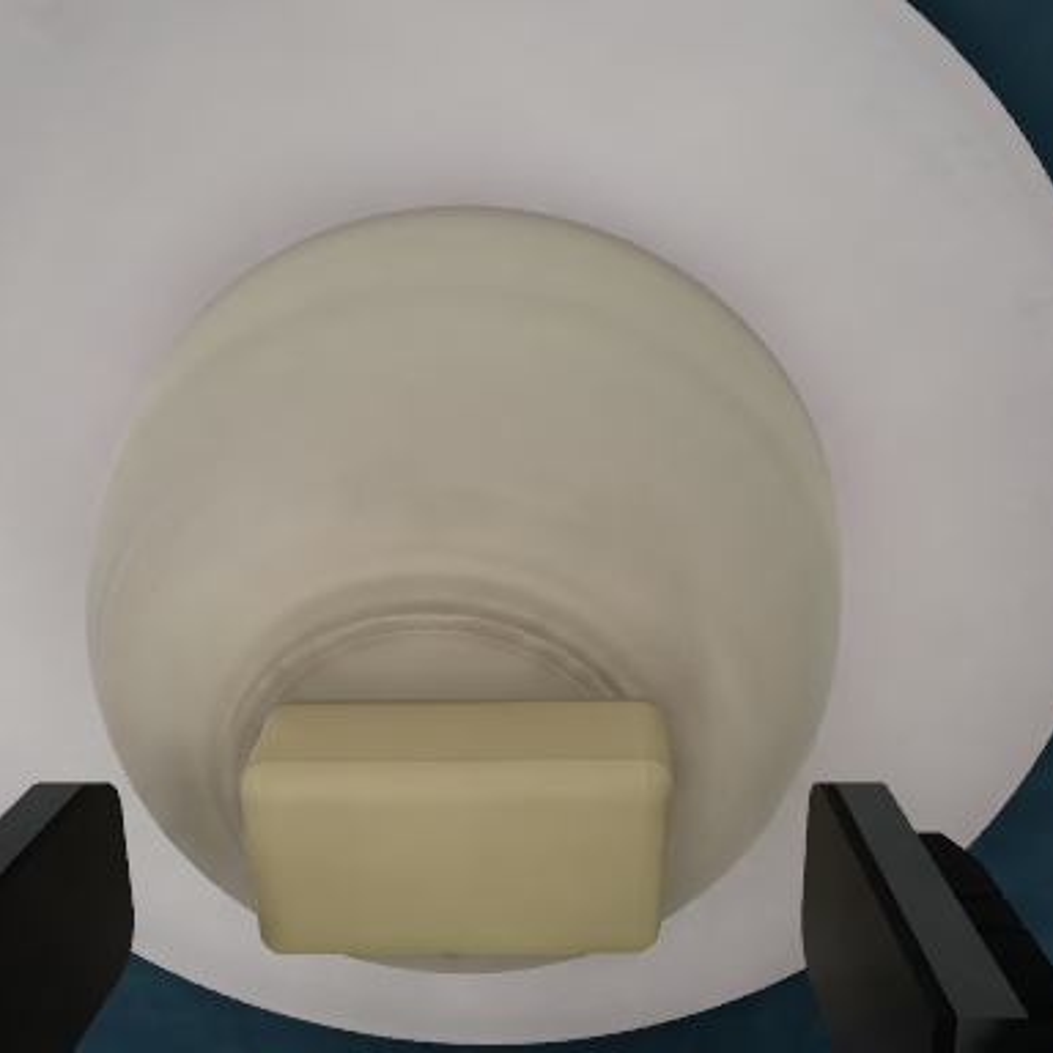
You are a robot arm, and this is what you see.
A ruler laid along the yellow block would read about 1.6 inches.
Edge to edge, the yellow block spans 1.0 inches.
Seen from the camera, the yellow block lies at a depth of 4.0 inches.
